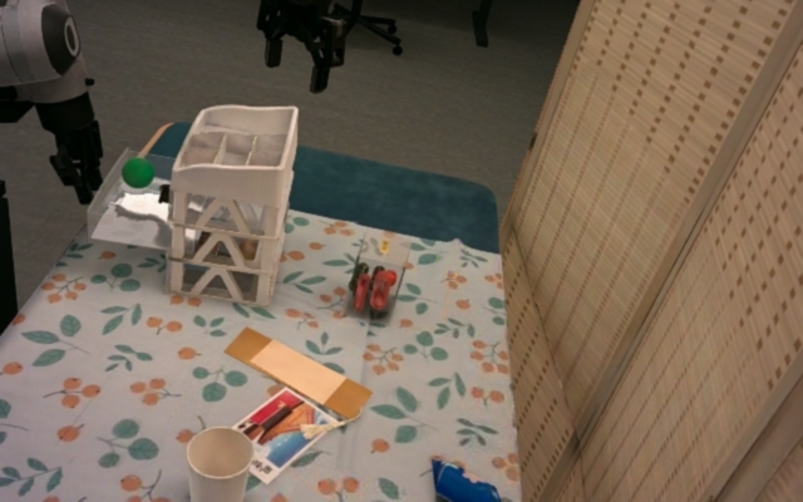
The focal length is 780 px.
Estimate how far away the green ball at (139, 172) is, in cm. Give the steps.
Real span ≈ 5.0 cm
Edge pixels: (122, 172), (154, 172)
Span in the image = 154 - 122 = 32 px
Depth = focal length × real span / span in the image = 780 × 5.0 / 32 = 121.9 cm
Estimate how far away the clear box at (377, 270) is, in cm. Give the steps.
Real span ≈ 14.1 cm
Edge pixels: (364, 319), (389, 233)
Span in the image = √((389 - 364)² + (319 - 233)²) = 90 px
Depth = focal length × real span / span in the image = 780 × 14.1 / 90 = 122.2 cm
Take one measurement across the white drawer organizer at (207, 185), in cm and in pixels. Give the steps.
Real span ≈ 29.2 cm
Edge pixels: (102, 180), (288, 208)
Span in the image = √((288 - 102)² + (208 - 180)²) = 188 px
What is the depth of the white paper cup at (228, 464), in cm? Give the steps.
Real span ≈ 6.7 cm
Edge pixels: (188, 464), (252, 464)
Span in the image = 252 - 188 = 64 px
Depth = focal length × real span / span in the image = 780 × 6.7 / 64 = 81.7 cm
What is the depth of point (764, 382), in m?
0.825
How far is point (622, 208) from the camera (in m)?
1.372
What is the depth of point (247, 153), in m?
1.190
